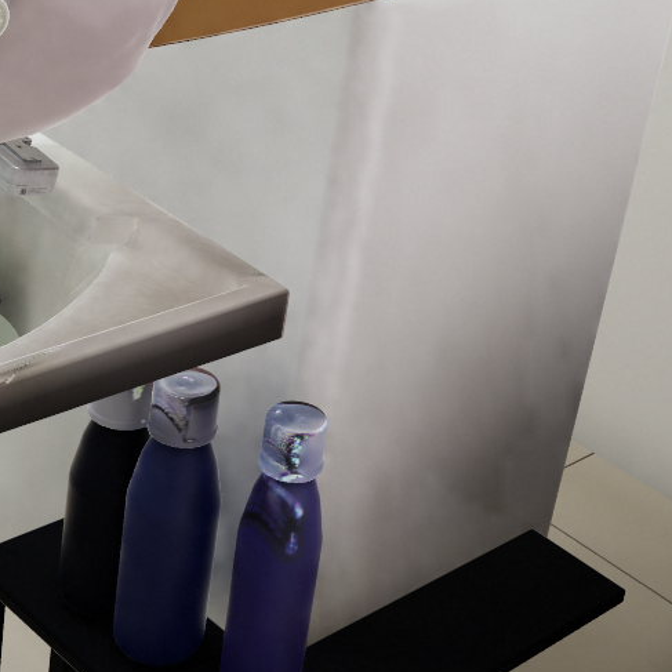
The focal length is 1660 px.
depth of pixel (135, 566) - 5.6 feet
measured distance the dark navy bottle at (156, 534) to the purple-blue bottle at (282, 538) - 0.5 feet
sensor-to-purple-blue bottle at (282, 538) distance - 5.3 feet
